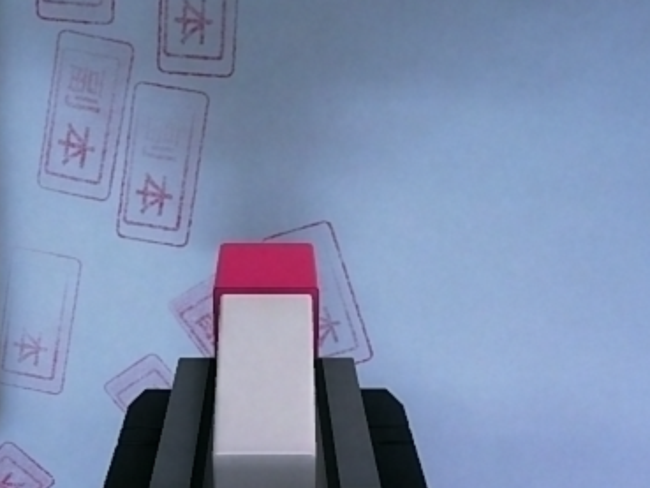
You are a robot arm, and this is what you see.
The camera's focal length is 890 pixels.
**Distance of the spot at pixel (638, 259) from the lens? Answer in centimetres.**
21.8 cm

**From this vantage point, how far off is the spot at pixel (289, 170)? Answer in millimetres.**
207 mm

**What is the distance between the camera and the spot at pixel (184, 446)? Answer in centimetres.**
12.0 cm

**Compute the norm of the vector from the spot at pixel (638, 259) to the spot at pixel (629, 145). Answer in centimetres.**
2.9 cm

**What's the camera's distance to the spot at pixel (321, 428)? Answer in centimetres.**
12.5 cm

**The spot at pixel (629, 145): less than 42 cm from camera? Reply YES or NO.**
YES

